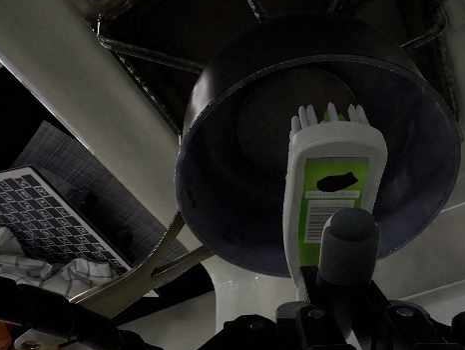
- side shift to align with the grate @ (x=104, y=30): 13.1 centimeters to the left.
- remaining stroke from the jaw tips to the grate @ (x=104, y=30): 13.4 centimeters.
- Own-frame vertical end effector shift toward the grate @ (x=104, y=30): Up.
